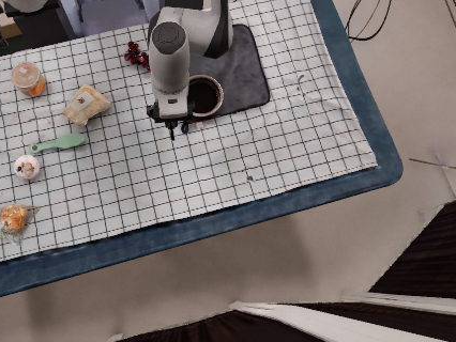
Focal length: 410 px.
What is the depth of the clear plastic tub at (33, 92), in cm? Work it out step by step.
Physical size ≈ 7.3 cm
Edges: (24, 95), (44, 80)
Apparent size = sqrt((44 - 24)^2 + (95 - 80)^2) = 25 px
Depth = focal length * physical size / apparent size = 410 * 7.3 / 25 = 119.7 cm
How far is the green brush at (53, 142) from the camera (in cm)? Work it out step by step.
Physical size ≈ 16.7 cm
Edges: (29, 148), (83, 137)
Apparent size = sqrt((83 - 29)^2 + (148 - 137)^2) = 55 px
Depth = focal length * physical size / apparent size = 410 * 16.7 / 55 = 124.5 cm
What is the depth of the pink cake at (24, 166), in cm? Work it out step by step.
Physical size ≈ 6.8 cm
Edges: (14, 166), (39, 166)
Apparent size = 39 - 14 = 25 px
Depth = focal length * physical size / apparent size = 410 * 6.8 / 25 = 111.5 cm
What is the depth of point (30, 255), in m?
1.147
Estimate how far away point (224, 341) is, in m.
0.790
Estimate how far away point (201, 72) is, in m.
1.278
